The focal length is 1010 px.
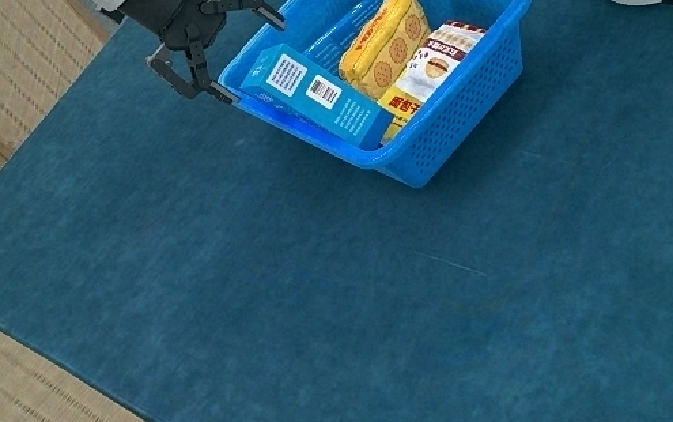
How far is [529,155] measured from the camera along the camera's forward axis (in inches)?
41.21

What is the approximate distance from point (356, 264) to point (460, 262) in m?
0.126

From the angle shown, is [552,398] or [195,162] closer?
[552,398]

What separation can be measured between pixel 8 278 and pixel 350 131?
2.040ft

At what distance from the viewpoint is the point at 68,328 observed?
1.274 m

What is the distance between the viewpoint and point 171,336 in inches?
45.80

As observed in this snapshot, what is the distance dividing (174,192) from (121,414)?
0.860m

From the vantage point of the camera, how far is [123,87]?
1588 mm

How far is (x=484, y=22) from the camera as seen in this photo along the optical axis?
113.8cm

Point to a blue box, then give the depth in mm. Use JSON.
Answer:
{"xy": [298, 94], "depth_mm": 1036}

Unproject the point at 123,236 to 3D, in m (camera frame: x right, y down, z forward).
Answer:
(-0.282, 0.033, 1.338)

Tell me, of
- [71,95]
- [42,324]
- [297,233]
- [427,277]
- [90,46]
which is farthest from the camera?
[90,46]

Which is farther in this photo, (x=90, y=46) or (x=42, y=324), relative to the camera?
(x=90, y=46)

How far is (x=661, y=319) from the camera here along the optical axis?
2.791 feet

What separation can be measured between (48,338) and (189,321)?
23.2 cm

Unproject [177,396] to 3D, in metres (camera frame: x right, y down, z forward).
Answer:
(-0.172, 0.201, 1.098)

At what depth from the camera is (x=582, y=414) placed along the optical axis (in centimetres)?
83.5

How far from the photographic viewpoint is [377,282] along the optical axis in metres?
1.049
